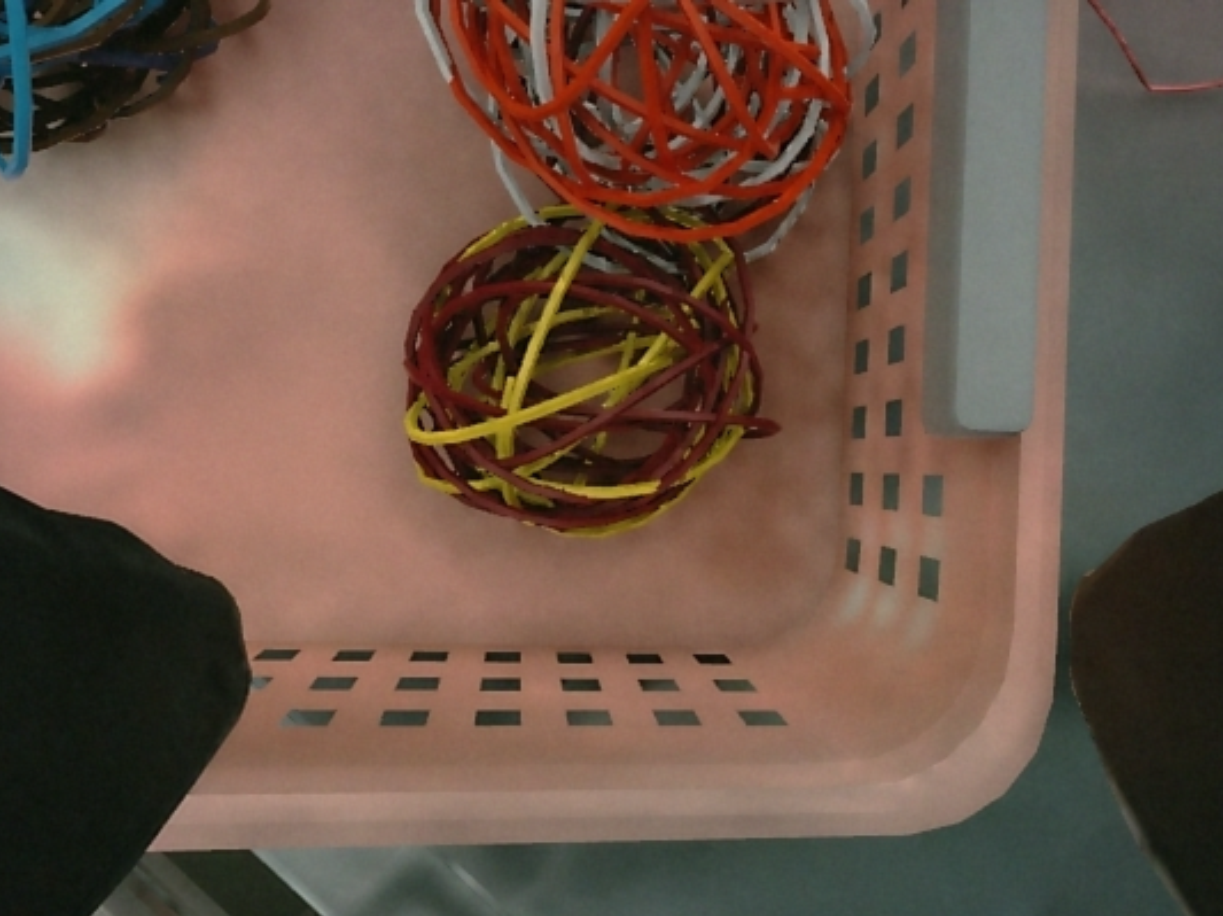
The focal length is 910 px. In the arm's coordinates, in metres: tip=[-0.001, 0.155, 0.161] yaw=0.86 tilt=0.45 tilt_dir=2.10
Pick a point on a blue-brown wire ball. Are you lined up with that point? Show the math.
Blue-brown wire ball: at (102, 21)
Where the gripper would land: (607, 502)
Gap right in the picture ≈ -0.081 m
Gap up in the picture ≈ 0.078 m
Picture right, in the arm's axes = (cos(yaw), sin(yaw)) = (cos(0.86), sin(0.86)) = (0.652, 0.758)
Picture up, in the arm's axes = (-sin(yaw), cos(yaw)) = (-0.758, 0.652)
Move = gap right × picture right + gap up × picture up = -0.081 × (0.652, 0.758) + 0.078 × (-0.758, 0.652) = (-0.112, -0.011) m
Target = tip + move = (-0.001, 0.155) + (-0.112, -0.011) = (-0.113, 0.144) m
Length of the move = √((-0.112)² + (-0.011)²) = 0.113 m
Lined up (within 0.02 m)? 0.113 ≥ 0.02, so no
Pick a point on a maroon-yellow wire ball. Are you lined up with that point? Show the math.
Maroon-yellow wire ball: at (689, 458)
Where the gripper would land: (607, 502)
Gap right in the picture ≈ 0.016 m
Gap up in the picture ≈ 0.009 m
Picture right, in the arm's axes = (cos(yaw), sin(yaw)) = (cos(0.86), sin(0.86)) = (0.652, 0.758)
Picture up, in the arm's axes = (-sin(yaw), cos(yaw)) = (-0.758, 0.652)
Move = gap right × picture right + gap up × picture up = 0.016 × (0.652, 0.758) + 0.009 × (-0.758, 0.652) = (0.004, 0.018) m
Target = tip + move = (-0.001, 0.155) + (0.004, 0.018) = (0.003, 0.173) m
Length of the move = √(0.004² + 0.018²) = 0.018 m
Lined up (within 0.02 m)? 0.018 < 0.02, so yes
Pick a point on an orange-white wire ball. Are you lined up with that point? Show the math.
Orange-white wire ball: at (712, 138)
Where the gripper would land: (607, 502)
Gap right in the picture ≈ 0.018 m
Gap up in the picture ≈ 0.065 m
Picture right, in the arm's axes = (cos(yaw), sin(yaw)) = (cos(0.86), sin(0.86)) = (0.652, 0.758)
Picture up, in the arm's axes = (-sin(yaw), cos(yaw)) = (-0.758, 0.652)
Move = gap right × picture right + gap up × picture up = 0.018 × (0.652, 0.758) + 0.065 × (-0.758, 0.652) = (-0.038, 0.056) m
Target = tip + move = (-0.001, 0.155) + (-0.038, 0.056) = (-0.039, 0.211) m
Length of the move = √((-0.038)² + 0.056²) = 0.068 m
Lined up (within 0.02 m)? 0.068 ≥ 0.02, so no
